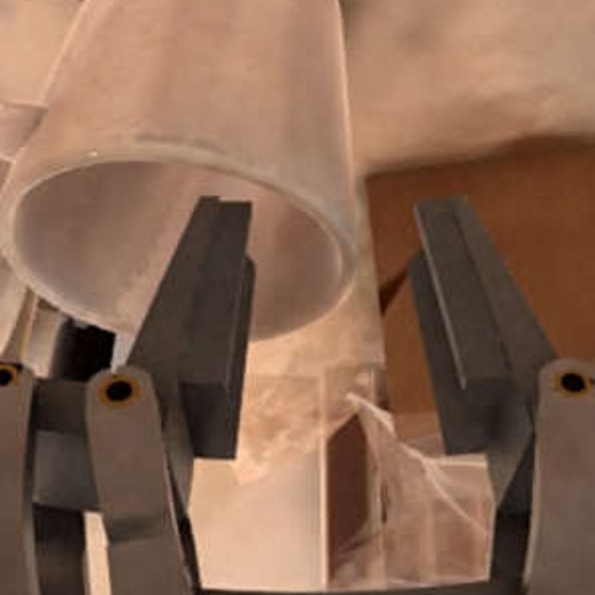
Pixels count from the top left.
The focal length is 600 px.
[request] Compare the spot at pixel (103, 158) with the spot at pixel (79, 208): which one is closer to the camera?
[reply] The spot at pixel (103, 158).
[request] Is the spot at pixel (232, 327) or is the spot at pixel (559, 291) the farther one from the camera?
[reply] The spot at pixel (559, 291).
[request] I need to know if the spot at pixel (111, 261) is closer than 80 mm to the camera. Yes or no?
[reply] No.
